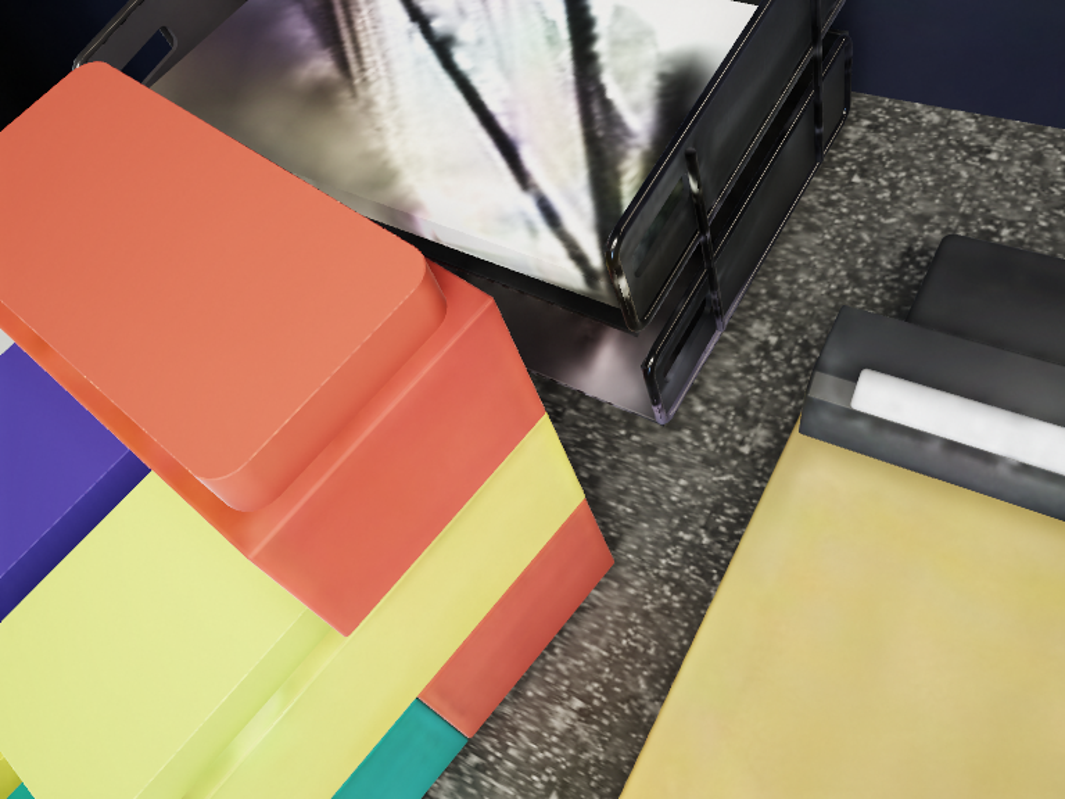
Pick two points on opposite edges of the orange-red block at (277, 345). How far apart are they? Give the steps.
Actual size ~ 20.3 cm
Endpoints: (17, 117), (461, 508)
Size in the image = sqrt((461 - 17)**2 + (508 - 117)**2) = 592 px
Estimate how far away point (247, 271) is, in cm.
29.2
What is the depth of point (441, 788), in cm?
42.5
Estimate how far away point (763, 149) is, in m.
0.55
